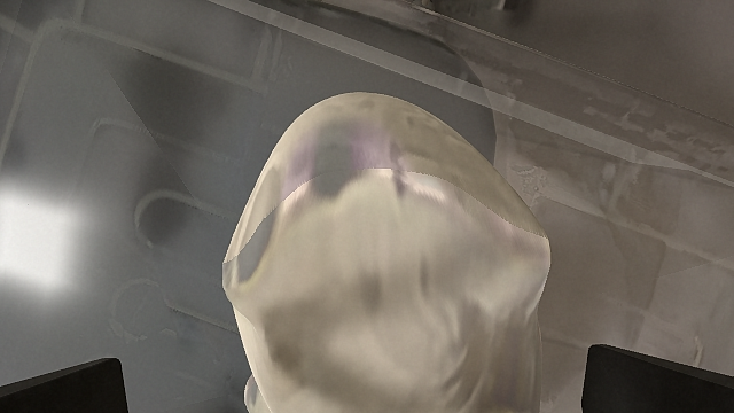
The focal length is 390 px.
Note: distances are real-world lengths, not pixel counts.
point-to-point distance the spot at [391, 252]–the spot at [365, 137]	3.6 cm.
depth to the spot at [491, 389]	10.4 cm.
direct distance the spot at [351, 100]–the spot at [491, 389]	9.6 cm.
